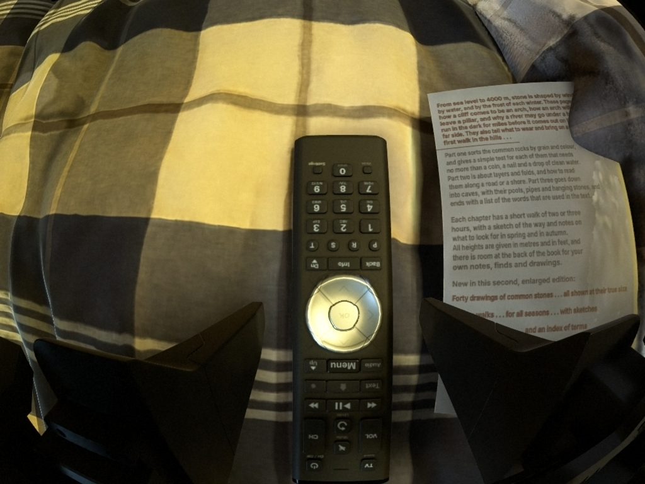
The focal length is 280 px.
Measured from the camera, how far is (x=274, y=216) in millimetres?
149

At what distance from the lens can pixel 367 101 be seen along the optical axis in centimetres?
15.6

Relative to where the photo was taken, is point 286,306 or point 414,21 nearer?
point 286,306

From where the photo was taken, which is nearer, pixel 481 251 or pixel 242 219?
pixel 481 251

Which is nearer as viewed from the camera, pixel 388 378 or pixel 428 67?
pixel 388 378

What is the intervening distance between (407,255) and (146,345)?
0.476 feet

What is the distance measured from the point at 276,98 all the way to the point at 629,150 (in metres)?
0.202

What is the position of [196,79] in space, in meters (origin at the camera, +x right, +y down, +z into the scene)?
(-0.083, -0.108, 0.155)

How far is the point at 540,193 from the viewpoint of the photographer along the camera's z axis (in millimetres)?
106

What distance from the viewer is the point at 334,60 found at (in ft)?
0.514

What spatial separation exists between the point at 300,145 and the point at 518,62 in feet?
0.556

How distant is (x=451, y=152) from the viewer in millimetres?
131

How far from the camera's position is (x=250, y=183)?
147 millimetres

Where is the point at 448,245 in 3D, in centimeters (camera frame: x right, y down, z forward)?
(6.0, 0.2, 12.5)

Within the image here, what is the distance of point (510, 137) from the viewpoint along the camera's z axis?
116 mm

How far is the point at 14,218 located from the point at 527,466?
1.037 feet

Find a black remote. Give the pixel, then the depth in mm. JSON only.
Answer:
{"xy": [331, 231], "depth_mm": 133}

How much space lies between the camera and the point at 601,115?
0.081 meters
